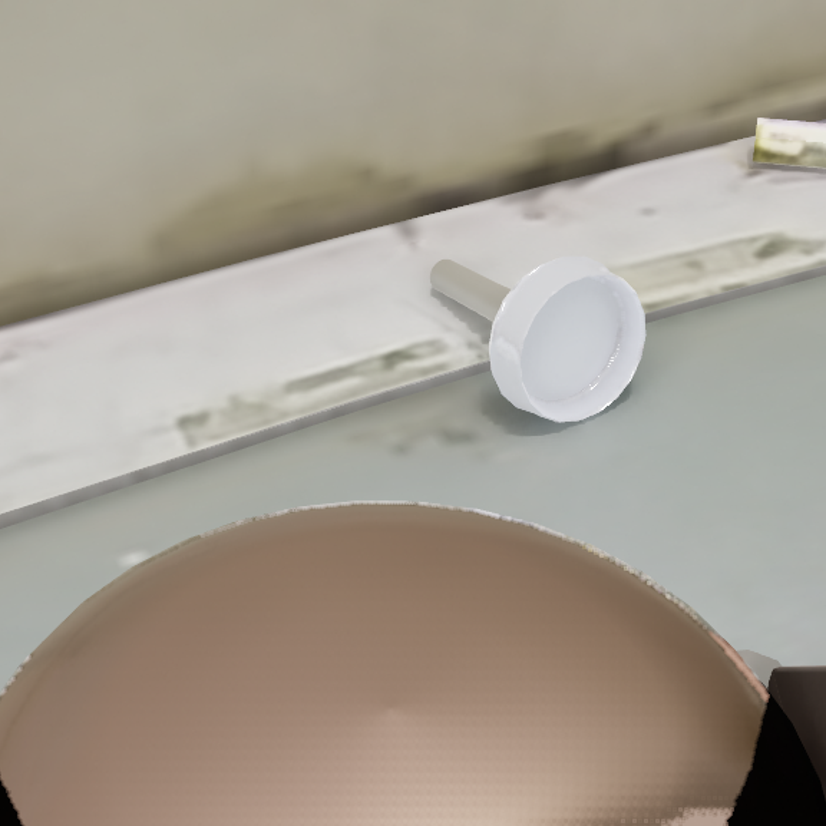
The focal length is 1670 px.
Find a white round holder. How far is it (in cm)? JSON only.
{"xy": [547, 367], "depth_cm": 55.0}
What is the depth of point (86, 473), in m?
0.53
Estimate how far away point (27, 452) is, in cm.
54.4
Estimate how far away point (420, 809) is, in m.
0.09
